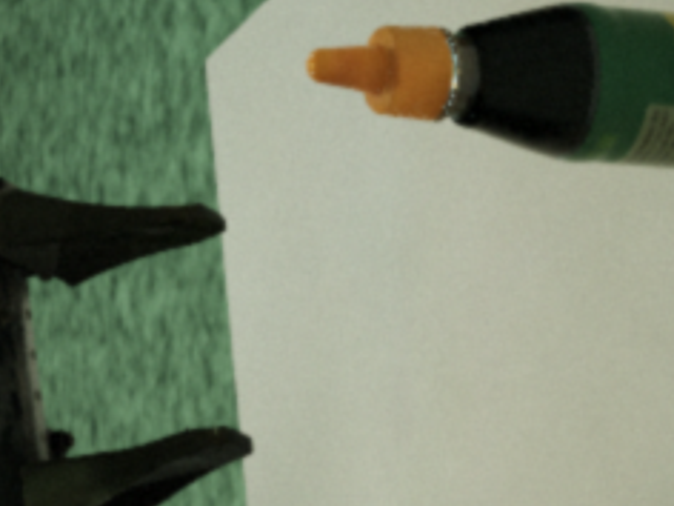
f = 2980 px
Q1. What's the as-the-crow-flies distance from the sauce bottle at <641, 58> to point <632, 250>?
A1. Just about 153 mm.

Q2. Which is farther out, the sauce bottle at <641, 58> or point <561, 398>?
A2. It would be point <561, 398>.

Q3. In this image, is point <629, 287> over 500 mm away from the camera? Return a boolean.
A3. true

Q4. Which one is closer up, point <366, 90> or point <304, 398>?
A4. Point <366, 90>, by the look of it.

